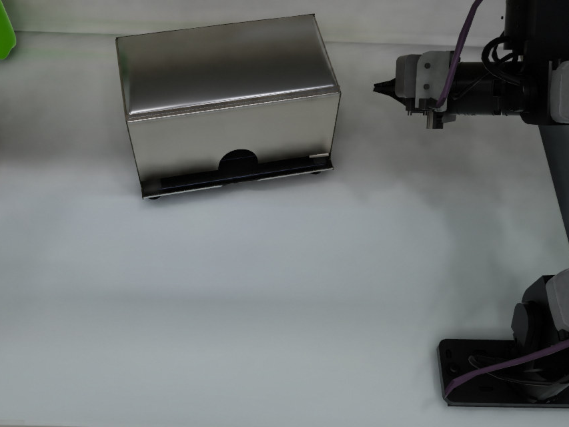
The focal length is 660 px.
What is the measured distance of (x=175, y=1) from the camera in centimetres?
94.0

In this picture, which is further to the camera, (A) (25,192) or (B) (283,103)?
(A) (25,192)

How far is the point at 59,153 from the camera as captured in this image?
2.842 ft

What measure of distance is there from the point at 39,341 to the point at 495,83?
56.8 centimetres

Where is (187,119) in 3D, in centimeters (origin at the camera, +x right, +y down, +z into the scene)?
(-10.6, -10.4, 72.6)

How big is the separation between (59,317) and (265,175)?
11.90 inches

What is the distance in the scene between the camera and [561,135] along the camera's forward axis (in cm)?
98.9

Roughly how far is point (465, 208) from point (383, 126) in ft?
0.528

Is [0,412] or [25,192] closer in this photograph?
[0,412]

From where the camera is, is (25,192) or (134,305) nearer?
(134,305)

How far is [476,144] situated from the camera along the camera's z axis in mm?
911

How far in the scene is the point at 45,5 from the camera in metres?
0.946

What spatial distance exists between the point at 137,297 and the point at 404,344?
31.2 centimetres

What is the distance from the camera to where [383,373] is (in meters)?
0.737

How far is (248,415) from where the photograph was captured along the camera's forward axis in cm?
70.4

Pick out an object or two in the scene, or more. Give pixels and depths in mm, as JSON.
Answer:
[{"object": "silver metallic box", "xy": [225, 66], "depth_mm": 733}]

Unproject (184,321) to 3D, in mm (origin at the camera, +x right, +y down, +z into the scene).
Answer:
(-114, 124, 755)

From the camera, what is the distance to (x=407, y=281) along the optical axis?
2.615 ft
